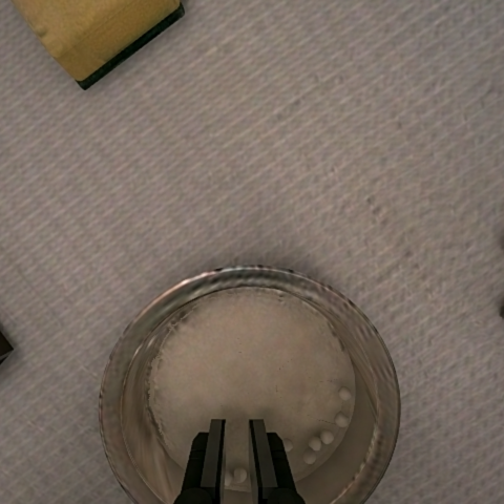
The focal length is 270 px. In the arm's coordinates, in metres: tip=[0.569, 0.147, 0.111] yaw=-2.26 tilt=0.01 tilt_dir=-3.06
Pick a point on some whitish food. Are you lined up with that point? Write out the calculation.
Whitish food: pixel (248, 382)
Spot straight below the gripper: (236, 419)
Gap right in the image ≈ 0.005 m
Gap up in the image ≈ 0.020 m
Image right, in the arm's axes = (cos(yaw), sin(yaw)) = (cos(-2.26), sin(-2.26)) = (-0.636, -0.772)
Image up, in the arm's axes = (-sin(yaw), cos(yaw)) = (0.772, -0.636)
Move = gap right * image right + gap up * image up = 0.005 * (-0.636, -0.772) + 0.020 * (0.772, -0.636) = (0.012, -0.017) m
Goal = tip + move = (0.569, 0.147) + (0.012, -0.017) = (0.581, 0.130) m
Length of the move = sqrt(0.012^2 + (-0.017)^2) = 0.021 m
Lined up (within 0.02 m)? 0.021 >= 0.02, so no
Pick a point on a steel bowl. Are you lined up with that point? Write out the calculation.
Steel bowl: pixel (128, 383)
Spot straight below the gripper: (236, 419)
Gap right in the image ≈ -0.051 m
Gap up in the image ≈ 0.027 m
Image right, in the arm's axes = (cos(yaw), sin(yaw)) = (cos(-2.26), sin(-2.26)) = (-0.636, -0.772)
Image up, in the arm's axes = (-sin(yaw), cos(yaw)) = (0.772, -0.636)
Move = gap right * image right + gap up * image up = -0.051 * (-0.636, -0.772) + 0.027 * (0.772, -0.636) = (0.053, 0.022) m
Goal = tip + move = (0.569, 0.147) + (0.053, 0.022) = (0.622, 0.169) m
Length of the move = sqrt(0.053^2 + 0.022^2) = 0.057 m
Lined up (within 0.02 m)? 0.057 >= 0.02, so no
